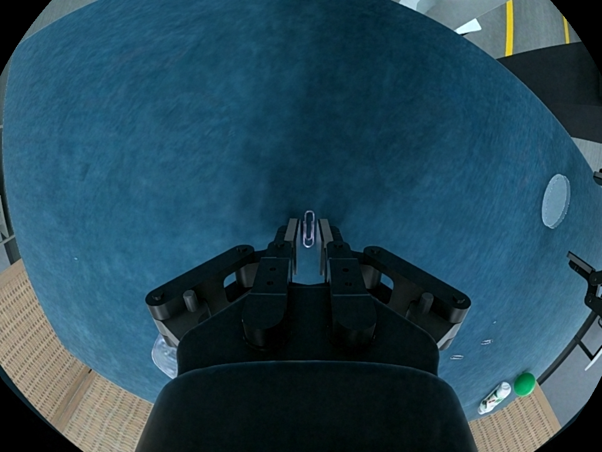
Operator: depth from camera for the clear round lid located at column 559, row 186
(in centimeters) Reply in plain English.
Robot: Looking through the camera, the clear round lid located at column 559, row 186 is about 13.9 cm away.
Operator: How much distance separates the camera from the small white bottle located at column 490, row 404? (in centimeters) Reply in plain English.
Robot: The distance from the camera to the small white bottle located at column 490, row 404 is 29.3 cm.
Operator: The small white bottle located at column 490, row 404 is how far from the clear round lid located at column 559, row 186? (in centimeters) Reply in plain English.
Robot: The segment joining the clear round lid located at column 559, row 186 and the small white bottle located at column 490, row 404 has a length of 50.7 cm.
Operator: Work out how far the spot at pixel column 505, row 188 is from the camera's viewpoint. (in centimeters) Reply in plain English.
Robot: In this image, the depth of the spot at pixel column 505, row 188 is roughly 14.8 cm.
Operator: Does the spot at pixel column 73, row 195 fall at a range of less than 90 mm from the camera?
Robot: no
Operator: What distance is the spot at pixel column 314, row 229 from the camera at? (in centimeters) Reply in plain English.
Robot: The spot at pixel column 314, row 229 sits 16.9 cm from the camera.
